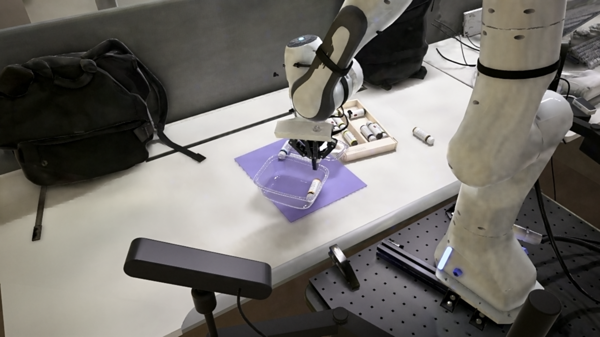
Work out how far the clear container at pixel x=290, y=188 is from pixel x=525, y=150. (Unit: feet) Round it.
2 feet or so.
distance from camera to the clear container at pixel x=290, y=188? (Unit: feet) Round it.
4 feet.
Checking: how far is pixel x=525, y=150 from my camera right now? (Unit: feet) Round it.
Maybe 2 feet.
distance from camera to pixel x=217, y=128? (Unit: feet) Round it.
Depth: 5 feet.
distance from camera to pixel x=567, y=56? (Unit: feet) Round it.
About 6 feet from the camera.
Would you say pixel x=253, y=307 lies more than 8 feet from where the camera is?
No.
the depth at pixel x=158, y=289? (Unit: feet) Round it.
3 feet, roughly.
